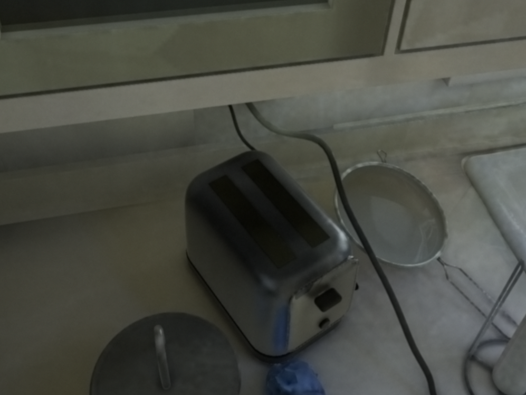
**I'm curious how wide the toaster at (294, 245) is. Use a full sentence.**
To fit around the toaster at (294, 245), the fingers should spread 28.6cm.

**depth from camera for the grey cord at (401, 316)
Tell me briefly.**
The grey cord at (401, 316) is at a depth of 81.3cm.

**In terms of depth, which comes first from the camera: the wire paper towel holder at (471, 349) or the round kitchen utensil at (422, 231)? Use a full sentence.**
Between the wire paper towel holder at (471, 349) and the round kitchen utensil at (422, 231), the one more in the foreground is the wire paper towel holder.

